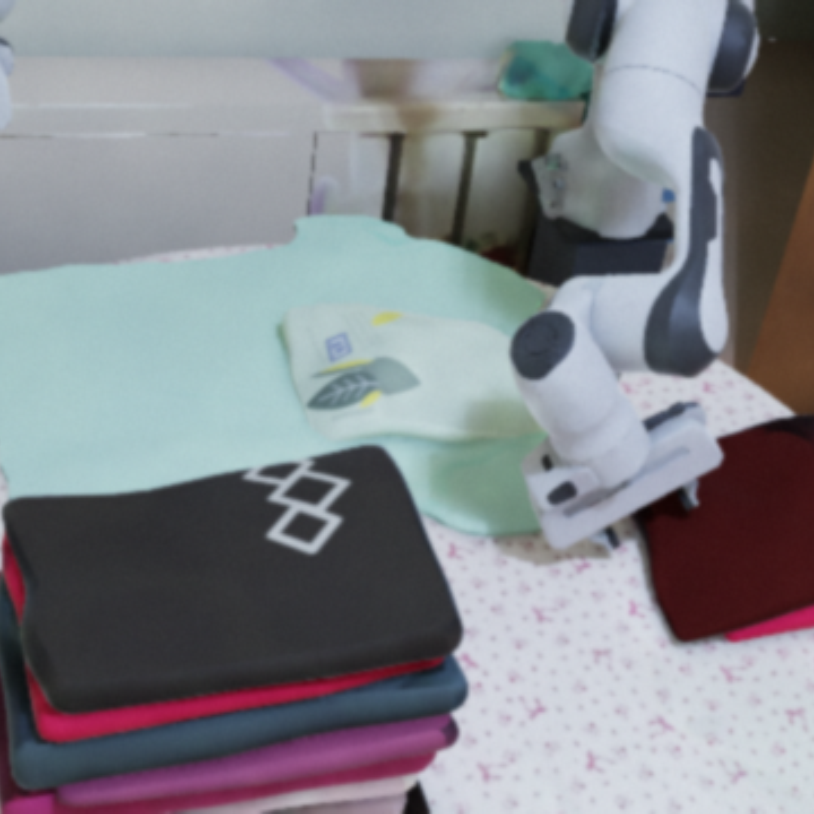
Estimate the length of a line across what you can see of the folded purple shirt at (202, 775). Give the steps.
True size ≈ 29.8 cm
Edge pixels: (59, 801), (458, 729)
Apparent size = √((458 − 59)² + (801 − 729)²) = 405 px
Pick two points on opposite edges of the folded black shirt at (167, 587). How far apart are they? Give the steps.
True size ≈ 31.4 cm
Edge pixels: (23, 609), (434, 548)
Apparent size = √((434 − 23)² + (609 − 548)²) = 416 px
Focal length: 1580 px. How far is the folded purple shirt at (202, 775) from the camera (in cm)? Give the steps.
Distance = focal length × true size ÷ apparent size = 1580 × 29.8 ÷ 405 = 116.3 cm
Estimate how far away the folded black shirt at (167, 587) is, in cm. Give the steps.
Distance = focal length × true size ÷ apparent size = 1580 × 31.4 ÷ 416 = 119.3 cm
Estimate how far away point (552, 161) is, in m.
2.241
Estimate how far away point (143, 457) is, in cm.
166.1
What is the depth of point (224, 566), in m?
1.242
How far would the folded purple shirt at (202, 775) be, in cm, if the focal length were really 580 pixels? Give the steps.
Distance = focal length × true size ÷ apparent size = 580 × 29.8 ÷ 405 = 42.7 cm
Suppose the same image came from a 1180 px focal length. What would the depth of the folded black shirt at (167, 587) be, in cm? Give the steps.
Distance = focal length × true size ÷ apparent size = 1180 × 31.4 ÷ 416 = 89.1 cm
